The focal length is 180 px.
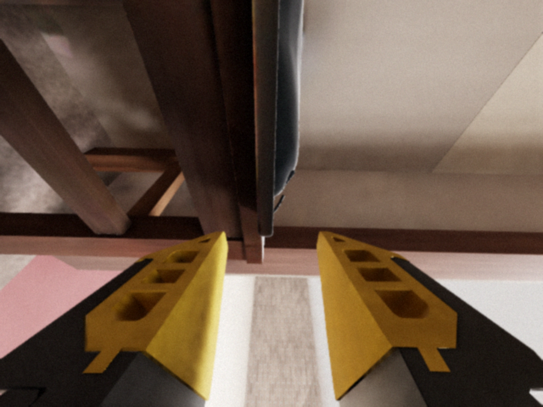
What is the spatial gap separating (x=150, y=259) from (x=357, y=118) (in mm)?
485

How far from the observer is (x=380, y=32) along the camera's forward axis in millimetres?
313

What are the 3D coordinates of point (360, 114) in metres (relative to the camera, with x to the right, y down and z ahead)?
(0.207, -0.209, 0.410)

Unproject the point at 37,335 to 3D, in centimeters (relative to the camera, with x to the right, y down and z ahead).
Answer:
(-5.0, 2.8, 3.8)

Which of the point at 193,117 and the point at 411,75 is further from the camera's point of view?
the point at 411,75

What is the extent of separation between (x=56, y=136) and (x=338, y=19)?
42.4cm

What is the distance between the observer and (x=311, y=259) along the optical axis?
1.101 feet

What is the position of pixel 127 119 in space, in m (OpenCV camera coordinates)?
(-0.352, -0.204, 0.431)

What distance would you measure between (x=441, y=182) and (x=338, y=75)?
416mm

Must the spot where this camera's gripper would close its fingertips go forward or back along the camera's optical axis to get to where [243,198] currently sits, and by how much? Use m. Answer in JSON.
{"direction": "forward", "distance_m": 0.073}

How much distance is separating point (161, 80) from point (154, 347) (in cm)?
14.7

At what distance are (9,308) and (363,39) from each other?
765 millimetres

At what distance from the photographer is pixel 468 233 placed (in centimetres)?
33.8

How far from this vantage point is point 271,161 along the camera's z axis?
0.114m

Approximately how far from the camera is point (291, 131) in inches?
9.06

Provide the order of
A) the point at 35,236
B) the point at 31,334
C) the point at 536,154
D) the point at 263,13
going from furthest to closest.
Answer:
the point at 536,154
the point at 31,334
the point at 35,236
the point at 263,13

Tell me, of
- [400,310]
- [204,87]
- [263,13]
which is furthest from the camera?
[204,87]

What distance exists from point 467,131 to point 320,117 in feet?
1.217

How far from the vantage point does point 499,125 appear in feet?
1.389

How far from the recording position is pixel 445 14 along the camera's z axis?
0.972 ft

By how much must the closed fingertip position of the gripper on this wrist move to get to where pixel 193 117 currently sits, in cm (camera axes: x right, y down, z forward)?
(-5.9, -8.3, 3.5)

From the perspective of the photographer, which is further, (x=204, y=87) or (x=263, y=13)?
(x=204, y=87)

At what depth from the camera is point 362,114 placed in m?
0.412

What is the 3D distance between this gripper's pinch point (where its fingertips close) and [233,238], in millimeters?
135

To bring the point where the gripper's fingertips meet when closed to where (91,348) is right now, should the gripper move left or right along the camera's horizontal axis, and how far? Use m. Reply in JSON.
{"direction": "left", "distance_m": 0.036}

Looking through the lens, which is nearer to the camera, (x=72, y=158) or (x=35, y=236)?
(x=72, y=158)

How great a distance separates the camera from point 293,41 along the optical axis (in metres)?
0.213
